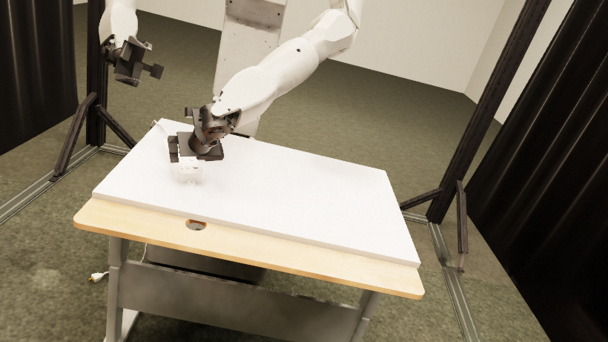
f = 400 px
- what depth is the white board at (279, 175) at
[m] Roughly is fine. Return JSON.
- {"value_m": 1.2}
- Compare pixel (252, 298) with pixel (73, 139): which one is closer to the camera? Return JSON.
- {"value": "pixel (252, 298)"}
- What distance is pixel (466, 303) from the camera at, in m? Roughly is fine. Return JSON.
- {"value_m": 1.9}
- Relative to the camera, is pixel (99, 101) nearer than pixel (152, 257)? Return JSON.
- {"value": false}
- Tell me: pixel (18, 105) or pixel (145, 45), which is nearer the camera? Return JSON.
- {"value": "pixel (145, 45)"}
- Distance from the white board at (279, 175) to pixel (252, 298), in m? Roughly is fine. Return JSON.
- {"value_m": 0.4}
